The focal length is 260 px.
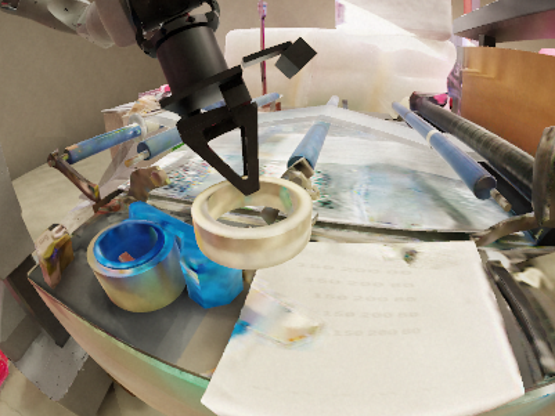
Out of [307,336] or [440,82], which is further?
[440,82]

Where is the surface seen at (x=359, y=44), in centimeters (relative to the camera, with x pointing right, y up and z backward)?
(45.9, 92.3, -123.1)

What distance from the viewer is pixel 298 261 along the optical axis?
0.936 feet

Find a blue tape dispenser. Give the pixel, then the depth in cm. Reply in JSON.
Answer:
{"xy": [151, 267], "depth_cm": 21.8}

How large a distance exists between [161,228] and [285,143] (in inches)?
19.26

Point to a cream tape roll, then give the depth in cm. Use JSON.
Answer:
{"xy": [215, 201], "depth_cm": 22.2}

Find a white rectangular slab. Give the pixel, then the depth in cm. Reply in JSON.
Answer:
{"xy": [431, 299], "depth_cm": 22.2}

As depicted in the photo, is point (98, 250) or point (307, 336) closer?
point (307, 336)

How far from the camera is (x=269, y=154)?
2.015ft

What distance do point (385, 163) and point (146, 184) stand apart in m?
0.49

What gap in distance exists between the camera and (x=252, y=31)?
1341mm

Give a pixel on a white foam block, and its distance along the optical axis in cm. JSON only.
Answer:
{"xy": [396, 8], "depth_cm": 99.1}

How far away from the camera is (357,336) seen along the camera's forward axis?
0.20 metres

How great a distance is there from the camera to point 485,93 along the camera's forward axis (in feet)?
2.03

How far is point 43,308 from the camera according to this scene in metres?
0.56

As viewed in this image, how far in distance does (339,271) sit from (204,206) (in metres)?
0.16

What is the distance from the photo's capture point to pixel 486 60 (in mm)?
562

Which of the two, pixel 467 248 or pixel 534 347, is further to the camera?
pixel 467 248

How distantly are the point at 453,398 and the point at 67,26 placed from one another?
910 mm

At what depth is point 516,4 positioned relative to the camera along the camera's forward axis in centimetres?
31.3

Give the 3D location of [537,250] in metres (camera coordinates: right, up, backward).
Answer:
(0.407, -0.081, -0.263)

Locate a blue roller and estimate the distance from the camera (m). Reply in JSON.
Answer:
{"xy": [170, 138], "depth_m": 0.448}
